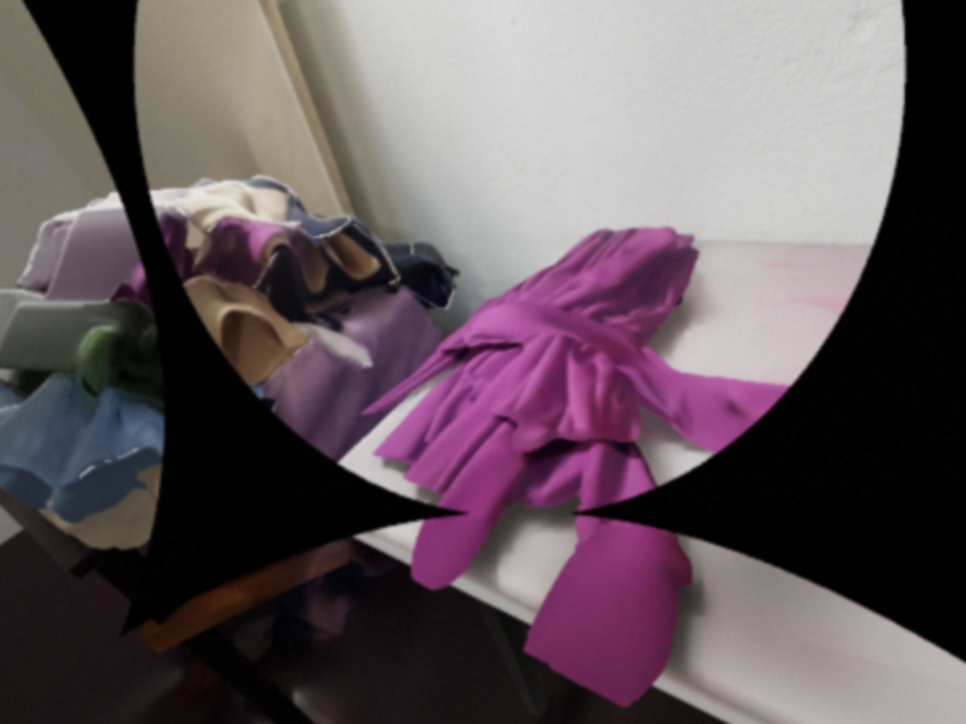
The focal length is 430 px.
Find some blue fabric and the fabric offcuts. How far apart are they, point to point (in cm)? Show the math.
Blue fabric: at (121, 441), depth: about 34.1 cm
Fabric offcuts: at (250, 256), depth: about 43.8 cm
Offset in the image plane: about 18.9 cm
Depth offset = 43.8 - 34.1 = 9.7 cm
Straight-line distance = sqrt(offset in the image plane^2 + depth offset^2) = sqrt(18.9^2 + 9.7^2) = 21.2 cm
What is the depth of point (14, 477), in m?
0.339
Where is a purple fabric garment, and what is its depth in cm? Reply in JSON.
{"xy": [465, 473], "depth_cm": 31.1}
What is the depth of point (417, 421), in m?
0.376
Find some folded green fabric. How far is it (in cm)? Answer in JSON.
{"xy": [56, 330], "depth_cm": 34.7}
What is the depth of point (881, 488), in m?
0.017
